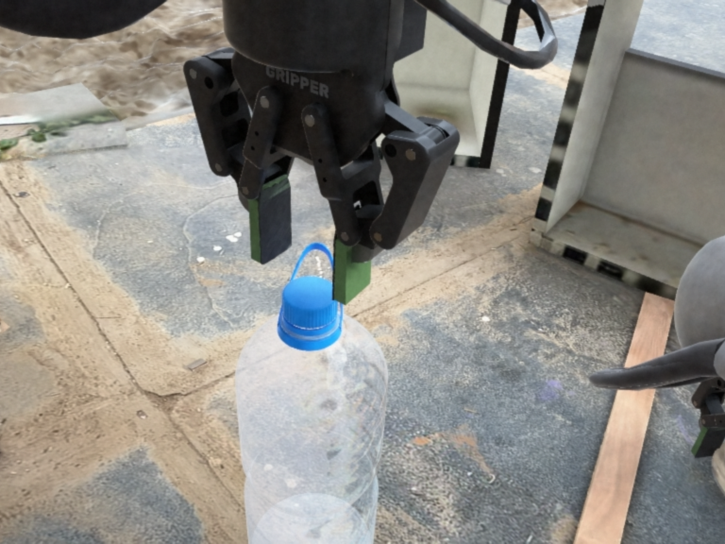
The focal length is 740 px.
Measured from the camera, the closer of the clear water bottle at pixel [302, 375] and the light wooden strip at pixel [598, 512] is the clear water bottle.
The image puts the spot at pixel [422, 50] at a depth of 134.1 centimetres.
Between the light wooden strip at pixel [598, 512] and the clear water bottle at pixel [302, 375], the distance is 40.2 centimetres.
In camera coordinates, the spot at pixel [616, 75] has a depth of 97.4 centimetres.
